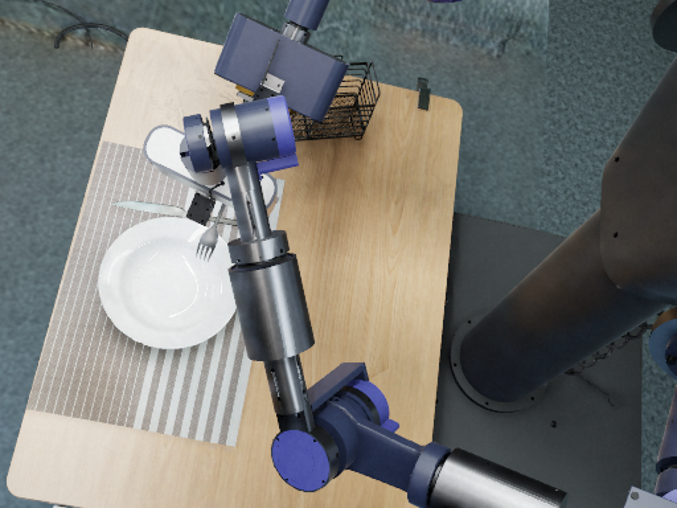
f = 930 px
### between the metal fork near (206, 240) and the spot at (480, 94) which is further from camera
A: the metal fork near (206, 240)
B: the spot at (480, 94)
B

### Work out how far the spot at (154, 304) is from the camera's viewpoint.
A: 3 feet
B: 5 feet
C: 1 foot
D: 8 feet
B

### Find the distance between the spot at (19, 164) and the camera.
A: 15 feet
B: 3 feet
C: 7 feet
D: 31 feet
C

### The spot at (373, 163) — depth?
A: 11 feet
B: 5 feet
B

### what depth is the spot at (612, 449) at
A: 3 feet
B: 6 feet
B

### Determine whether the spot at (209, 237) is positioned at a distance of less than 5.7 feet from the camera.
A: No
B: Yes
B

